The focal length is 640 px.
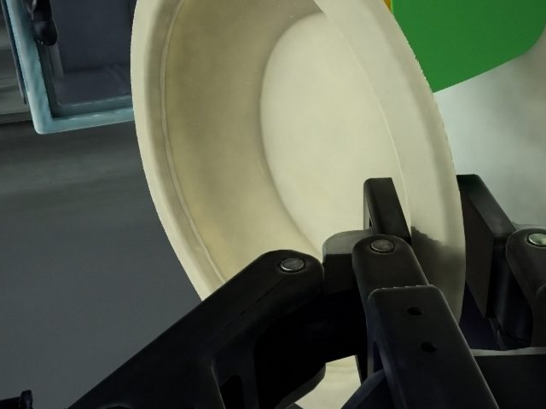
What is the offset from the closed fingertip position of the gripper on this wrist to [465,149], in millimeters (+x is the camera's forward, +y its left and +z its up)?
(149, -59, 30)

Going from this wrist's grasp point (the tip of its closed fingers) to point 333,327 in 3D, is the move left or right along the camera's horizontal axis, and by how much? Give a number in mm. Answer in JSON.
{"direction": "left", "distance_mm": 27}

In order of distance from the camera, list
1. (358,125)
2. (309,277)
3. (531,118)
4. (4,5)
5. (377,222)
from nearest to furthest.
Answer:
(309,277), (377,222), (358,125), (531,118), (4,5)

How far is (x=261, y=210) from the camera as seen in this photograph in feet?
0.836

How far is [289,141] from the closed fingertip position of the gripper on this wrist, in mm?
75

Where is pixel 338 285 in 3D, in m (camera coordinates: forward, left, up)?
(0.125, -0.013, -0.016)

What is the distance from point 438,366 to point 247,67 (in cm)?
16.9

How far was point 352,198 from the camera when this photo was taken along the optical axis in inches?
8.44

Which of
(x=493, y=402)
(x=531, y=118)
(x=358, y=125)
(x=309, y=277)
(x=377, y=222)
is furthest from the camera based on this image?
(x=531, y=118)

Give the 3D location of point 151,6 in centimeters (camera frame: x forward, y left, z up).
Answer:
(21.0, 4.0, 6.5)

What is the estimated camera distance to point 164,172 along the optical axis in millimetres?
249

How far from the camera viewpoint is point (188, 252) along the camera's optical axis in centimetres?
25.0

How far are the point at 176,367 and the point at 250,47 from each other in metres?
0.156

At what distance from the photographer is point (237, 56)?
0.763 ft

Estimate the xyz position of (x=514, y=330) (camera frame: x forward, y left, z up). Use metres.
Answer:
(0.130, -0.050, -0.026)

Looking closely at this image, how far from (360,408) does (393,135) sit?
0.215 ft

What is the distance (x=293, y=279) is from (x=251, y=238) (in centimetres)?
13.8

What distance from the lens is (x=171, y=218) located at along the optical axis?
0.252 metres

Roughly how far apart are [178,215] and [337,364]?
0.294 ft

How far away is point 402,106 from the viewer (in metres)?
0.131

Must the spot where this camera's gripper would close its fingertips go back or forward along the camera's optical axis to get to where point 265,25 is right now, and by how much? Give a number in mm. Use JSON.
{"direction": "forward", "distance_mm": 46}

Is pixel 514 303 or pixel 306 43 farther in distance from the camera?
pixel 306 43

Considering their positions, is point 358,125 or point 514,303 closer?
point 514,303

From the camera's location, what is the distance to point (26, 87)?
0.512 metres

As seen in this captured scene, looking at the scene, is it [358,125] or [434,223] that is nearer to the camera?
[434,223]

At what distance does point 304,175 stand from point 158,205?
6.3cm

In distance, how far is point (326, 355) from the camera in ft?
0.414
